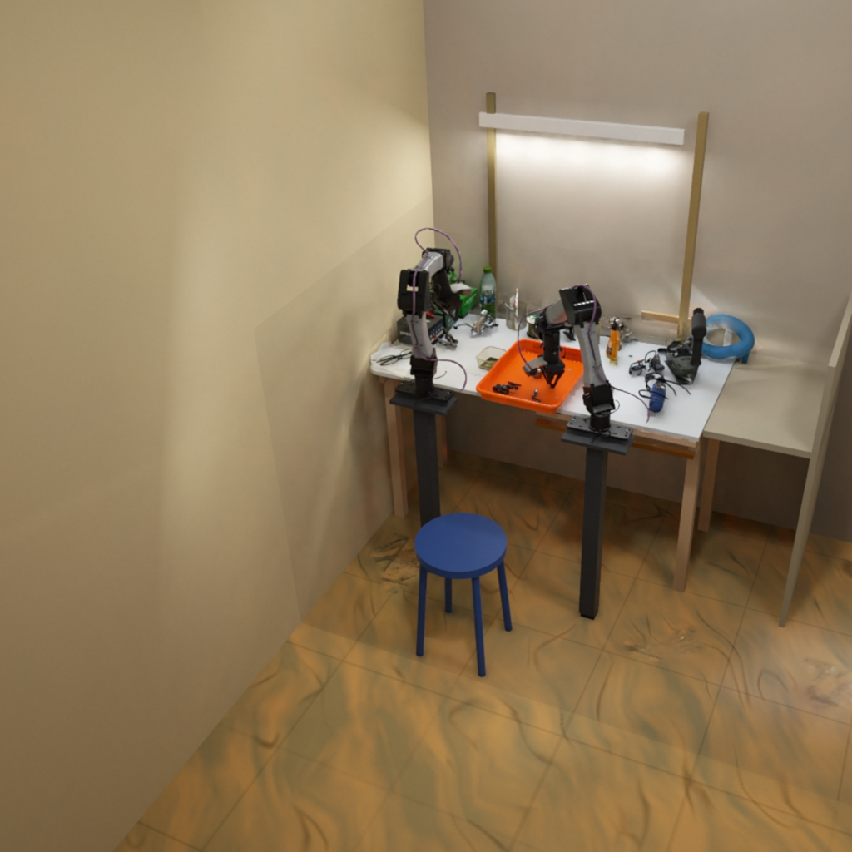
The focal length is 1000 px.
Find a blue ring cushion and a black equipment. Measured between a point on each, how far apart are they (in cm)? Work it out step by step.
Blue ring cushion: at (717, 323), depth ≈ 355.8 cm
Black equipment: at (680, 368), depth ≈ 341.5 cm
Offset in the image plane ≈ 23.9 cm
Depth offset = 355.8 - 341.5 = 14.3 cm
Straight-line distance = √(offset in the image plane² + depth offset²) = √(23.9² + 14.3²) = 27.9 cm
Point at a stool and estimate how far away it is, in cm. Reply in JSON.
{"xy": [460, 534], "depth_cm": 327.2}
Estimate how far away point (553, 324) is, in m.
3.30
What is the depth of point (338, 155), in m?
3.19
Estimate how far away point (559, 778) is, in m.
3.00
